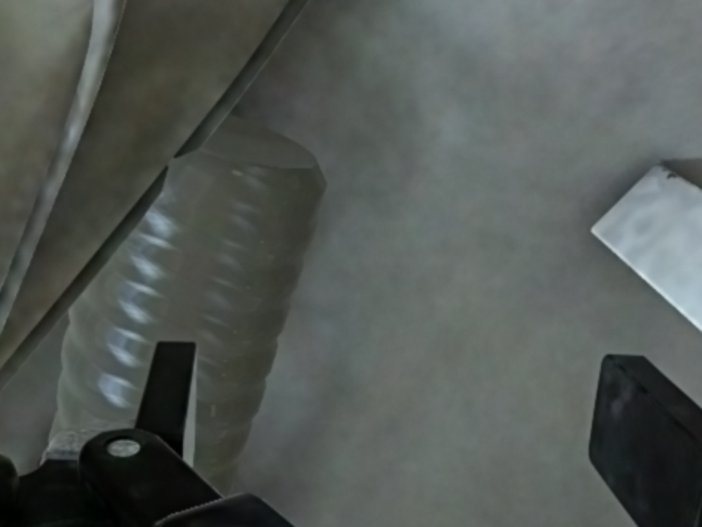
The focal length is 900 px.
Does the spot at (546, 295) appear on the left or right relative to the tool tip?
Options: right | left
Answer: right
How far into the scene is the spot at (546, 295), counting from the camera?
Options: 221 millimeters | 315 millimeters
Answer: 315 millimeters
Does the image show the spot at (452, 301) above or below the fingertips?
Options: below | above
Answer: above
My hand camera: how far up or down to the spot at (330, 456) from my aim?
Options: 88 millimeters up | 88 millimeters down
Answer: 88 millimeters down
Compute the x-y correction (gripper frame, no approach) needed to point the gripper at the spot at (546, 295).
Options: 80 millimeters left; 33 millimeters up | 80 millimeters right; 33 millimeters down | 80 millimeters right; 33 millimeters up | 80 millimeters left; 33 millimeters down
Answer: 80 millimeters right; 33 millimeters down
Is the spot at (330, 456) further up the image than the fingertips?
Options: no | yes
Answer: no
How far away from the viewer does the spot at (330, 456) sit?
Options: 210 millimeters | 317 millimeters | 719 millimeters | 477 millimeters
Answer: 317 millimeters
